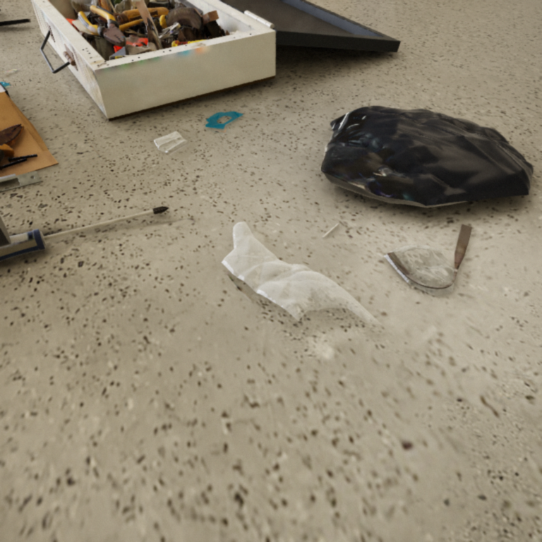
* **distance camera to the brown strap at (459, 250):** 50.9cm
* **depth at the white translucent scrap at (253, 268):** 46.2cm
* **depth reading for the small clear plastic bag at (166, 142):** 66.3cm
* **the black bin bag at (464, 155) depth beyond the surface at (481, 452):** 22.7cm
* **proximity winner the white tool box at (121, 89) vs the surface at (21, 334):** the surface at (21, 334)
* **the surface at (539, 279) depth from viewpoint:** 48.2cm
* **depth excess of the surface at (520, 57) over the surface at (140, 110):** 23.1cm
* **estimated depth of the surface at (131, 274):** 47.6cm
